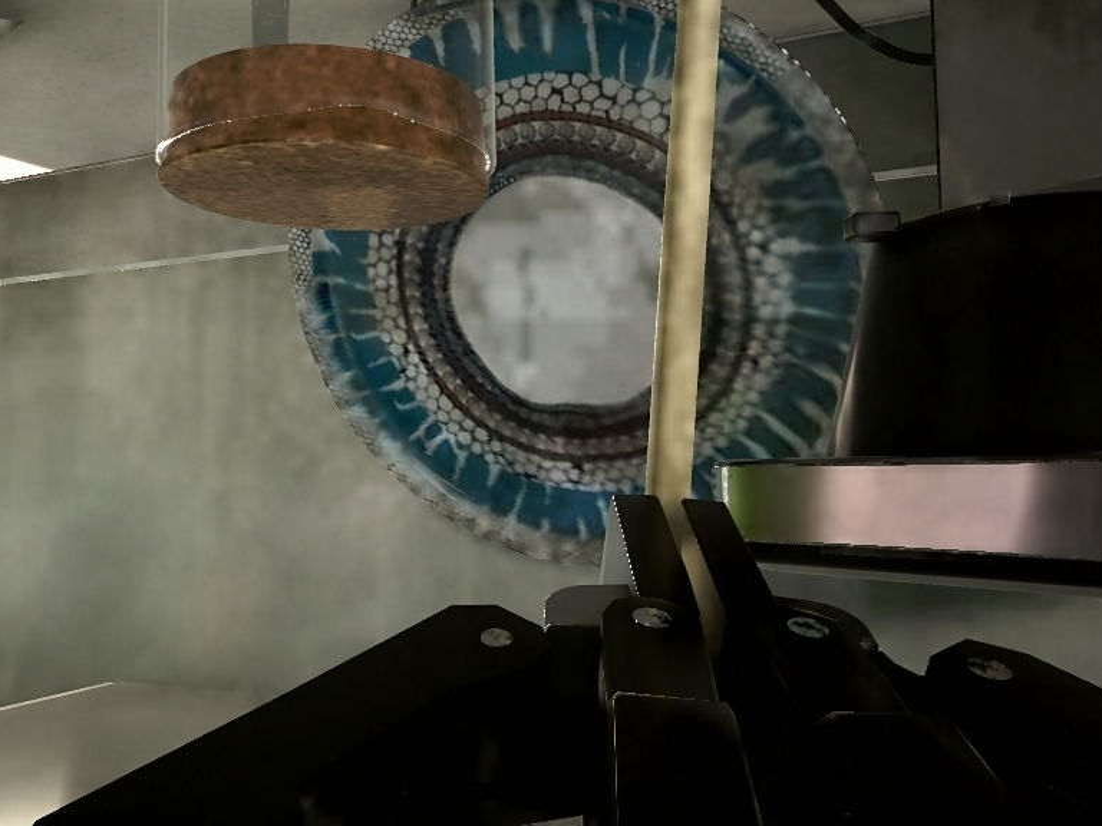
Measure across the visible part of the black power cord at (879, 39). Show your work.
Physical size ≈ 6.7 cm
Opposite edges: (822, 8), (928, 65)
Size in pixels = √((928 - 822)² + (65 - 8)²) = 120 px
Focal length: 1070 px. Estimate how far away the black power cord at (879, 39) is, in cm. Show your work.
Depth = focal length × physical size / size in pixels = 1070 × 6.7 / 120 = 59.7 cm
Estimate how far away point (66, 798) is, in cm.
63.3
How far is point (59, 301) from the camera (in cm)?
107.6
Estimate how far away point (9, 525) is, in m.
1.091
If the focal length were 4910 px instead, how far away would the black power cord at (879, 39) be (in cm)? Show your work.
Depth = focal length × physical size / size in pixels = 4910 × 6.7 / 120 = 274.1 cm
